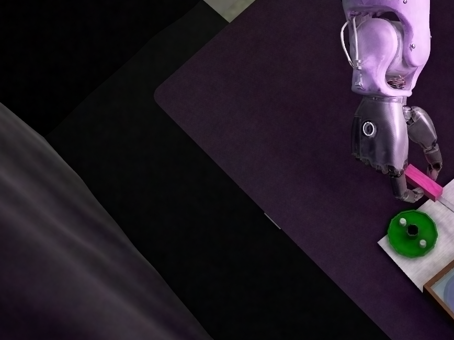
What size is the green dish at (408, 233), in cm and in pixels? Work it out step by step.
Physical span ≈ 7.4 cm
Edges: (389, 226), (436, 241)
Span in the image = √((436 - 389)² + (241 - 226)²) = 49 px
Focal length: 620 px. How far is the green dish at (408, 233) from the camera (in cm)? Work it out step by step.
Distance = focal length × physical span / span in the image = 620 × 7.4 / 49 = 93.6 cm
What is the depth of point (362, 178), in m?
1.026
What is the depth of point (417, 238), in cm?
96.0
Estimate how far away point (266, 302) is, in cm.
171.3
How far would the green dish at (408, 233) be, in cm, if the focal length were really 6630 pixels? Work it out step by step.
Distance = focal length × physical span / span in the image = 6630 × 7.4 / 49 = 1001.3 cm
